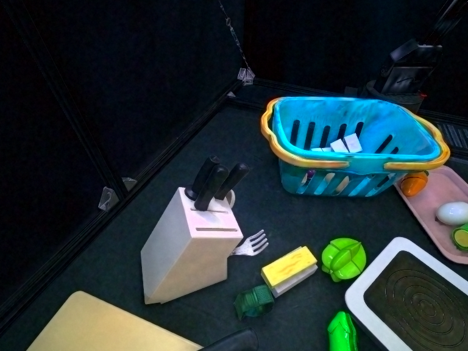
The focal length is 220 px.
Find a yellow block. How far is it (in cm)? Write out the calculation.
Position in the image: (286, 269)
Edges: (284, 257), (294, 275)
Size in the image = √((294 − 284)² + (275 − 257)²) = 21 px
Physical size ≈ 2.6 cm
Depth = focal length × physical size ÷ size in the image = 220 × 2.6 ÷ 21 = 27.2 cm
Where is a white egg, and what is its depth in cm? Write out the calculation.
Position in the image: (457, 214)
Edges: (452, 201), (452, 225)
Size in the image = 225 − 201 = 24 px
Physical size ≈ 3.9 cm
Depth = focal length × physical size ÷ size in the image = 220 × 3.9 ÷ 24 = 35.8 cm
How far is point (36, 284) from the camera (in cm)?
29.1
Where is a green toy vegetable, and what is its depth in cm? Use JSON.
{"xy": [336, 333], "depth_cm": 25.5}
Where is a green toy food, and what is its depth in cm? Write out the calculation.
Position in the image: (339, 261)
Edges: (322, 270), (350, 256)
Size in the image = √((350 − 322)² + (270 − 256)²) = 31 px
Physical size ≈ 4.4 cm
Depth = focal length × physical size ÷ size in the image = 220 × 4.4 ÷ 31 = 31.2 cm
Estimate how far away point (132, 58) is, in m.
0.35
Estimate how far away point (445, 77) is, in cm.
61.7
